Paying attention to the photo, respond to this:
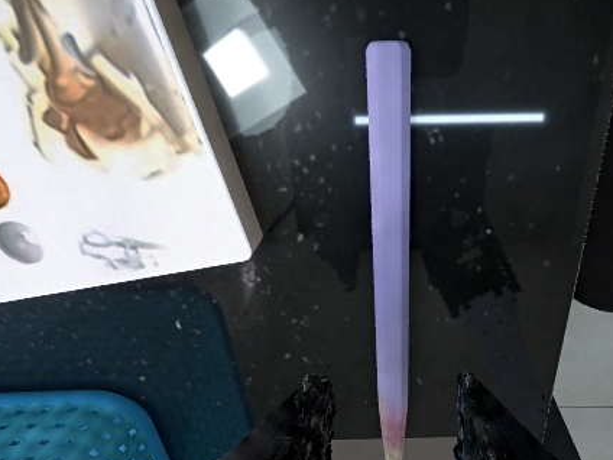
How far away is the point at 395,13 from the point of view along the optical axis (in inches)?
3.48

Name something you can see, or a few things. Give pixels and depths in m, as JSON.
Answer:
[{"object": "purple stick", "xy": [396, 97], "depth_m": 0.091}]

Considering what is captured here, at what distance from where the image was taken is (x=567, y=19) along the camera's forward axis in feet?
0.266

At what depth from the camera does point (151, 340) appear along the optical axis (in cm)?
13.5

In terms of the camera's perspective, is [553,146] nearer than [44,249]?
Yes

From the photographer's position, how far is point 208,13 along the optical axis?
0.096 m

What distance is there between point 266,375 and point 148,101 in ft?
0.268

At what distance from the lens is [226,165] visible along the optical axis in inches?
4.02

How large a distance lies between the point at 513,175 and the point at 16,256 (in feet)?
0.389

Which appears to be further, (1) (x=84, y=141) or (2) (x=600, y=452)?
(2) (x=600, y=452)

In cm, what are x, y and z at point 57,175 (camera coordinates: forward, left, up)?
(10.6, 5.0, 1.0)

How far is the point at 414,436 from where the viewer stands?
13.5 cm

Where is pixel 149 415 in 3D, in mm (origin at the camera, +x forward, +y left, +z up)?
(149, 49, -61)

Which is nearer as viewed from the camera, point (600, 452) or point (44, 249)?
point (44, 249)

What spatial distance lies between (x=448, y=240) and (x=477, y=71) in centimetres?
4.0

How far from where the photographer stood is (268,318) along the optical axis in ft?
0.410

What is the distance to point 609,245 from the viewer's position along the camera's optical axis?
1.108 ft

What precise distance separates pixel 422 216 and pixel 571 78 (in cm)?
4.4
